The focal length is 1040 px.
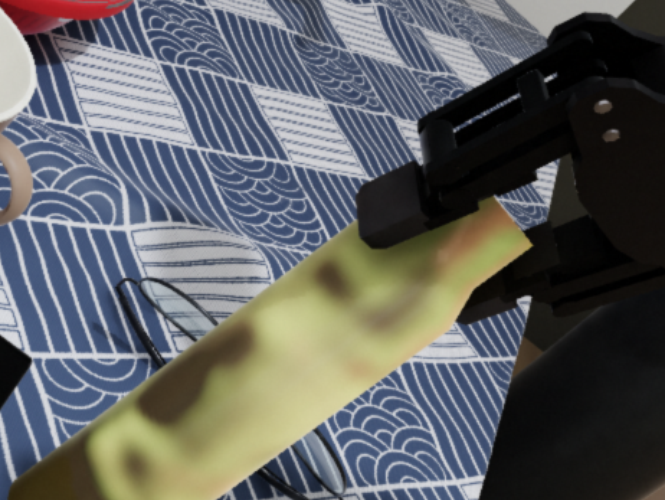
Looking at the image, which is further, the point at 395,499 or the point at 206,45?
the point at 206,45

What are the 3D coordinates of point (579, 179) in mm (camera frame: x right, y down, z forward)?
(59, -17, 252)

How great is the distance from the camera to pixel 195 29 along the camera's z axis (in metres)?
0.698

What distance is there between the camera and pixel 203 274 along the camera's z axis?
1.710 feet

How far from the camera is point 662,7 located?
6.507ft

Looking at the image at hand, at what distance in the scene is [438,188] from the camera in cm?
26.2

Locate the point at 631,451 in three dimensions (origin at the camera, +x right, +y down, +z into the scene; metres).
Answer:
(0.212, 0.142, 0.771)

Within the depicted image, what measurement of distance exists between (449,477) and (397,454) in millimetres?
35

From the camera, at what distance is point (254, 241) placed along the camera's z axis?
0.567 meters

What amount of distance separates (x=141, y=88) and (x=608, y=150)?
1.334 feet

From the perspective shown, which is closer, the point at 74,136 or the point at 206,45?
the point at 74,136

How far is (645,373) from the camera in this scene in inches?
29.50

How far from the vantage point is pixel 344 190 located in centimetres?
68.3

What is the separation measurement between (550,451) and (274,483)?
0.395 metres

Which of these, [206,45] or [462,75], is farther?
[462,75]

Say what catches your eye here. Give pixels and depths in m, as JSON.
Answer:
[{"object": "yellow bottle", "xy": [359, 326], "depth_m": 0.278}, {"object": "black thin rimmed eyeglasses", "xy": [153, 291], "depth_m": 0.468}]

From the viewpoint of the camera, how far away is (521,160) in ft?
0.820

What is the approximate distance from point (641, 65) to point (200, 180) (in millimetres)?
364
